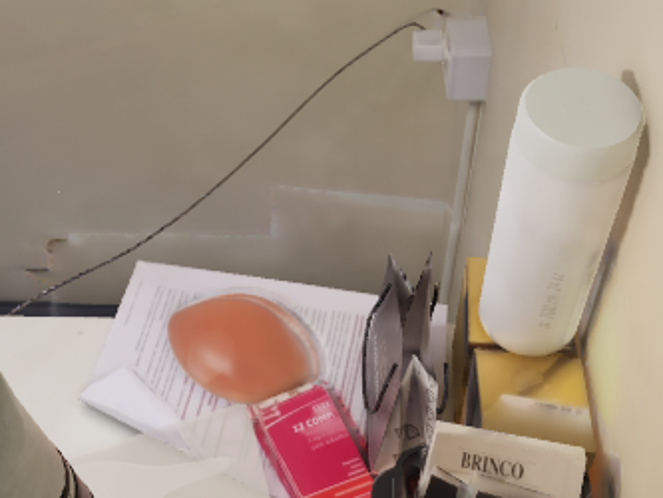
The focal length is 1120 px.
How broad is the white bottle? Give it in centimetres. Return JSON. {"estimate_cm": 7.2}
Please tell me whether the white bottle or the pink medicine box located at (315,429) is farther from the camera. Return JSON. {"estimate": "pink medicine box"}
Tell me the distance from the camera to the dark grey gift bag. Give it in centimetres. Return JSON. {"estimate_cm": 93.6}
